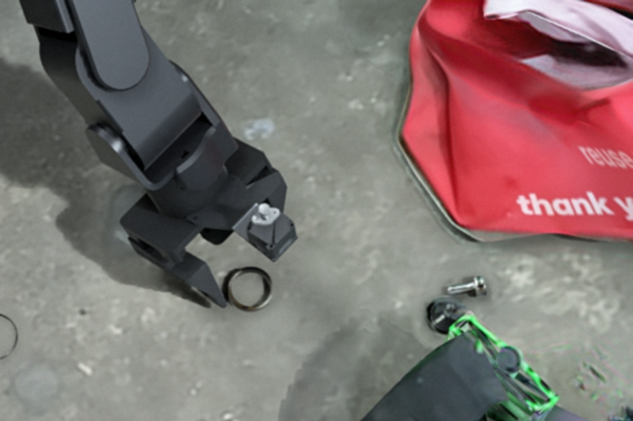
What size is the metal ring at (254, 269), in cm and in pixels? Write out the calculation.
Real size: about 3.5 cm
Edge pixels: (250, 266), (250, 312)
Size in pixels = 312 - 266 = 46 px
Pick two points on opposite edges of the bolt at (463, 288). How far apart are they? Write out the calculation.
Real size: about 3.0 cm
Edge pixels: (446, 291), (485, 285)
Size in pixels = sqrt((485 - 446)^2 + (291 - 285)^2) = 39 px
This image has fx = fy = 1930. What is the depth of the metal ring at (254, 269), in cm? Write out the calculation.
Depth = focal length * real size / size in pixels = 1930 * 3.5 / 46 = 146.8 cm
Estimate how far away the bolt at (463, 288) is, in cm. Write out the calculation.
Depth = focal length * real size / size in pixels = 1930 * 3.0 / 39 = 148.5 cm
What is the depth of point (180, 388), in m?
1.44
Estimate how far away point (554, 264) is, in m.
1.48
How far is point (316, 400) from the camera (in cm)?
143.5
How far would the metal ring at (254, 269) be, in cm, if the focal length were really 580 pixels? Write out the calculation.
Depth = focal length * real size / size in pixels = 580 * 3.5 / 46 = 44.1 cm
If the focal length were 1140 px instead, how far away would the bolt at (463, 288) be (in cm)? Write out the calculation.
Depth = focal length * real size / size in pixels = 1140 * 3.0 / 39 = 87.7 cm
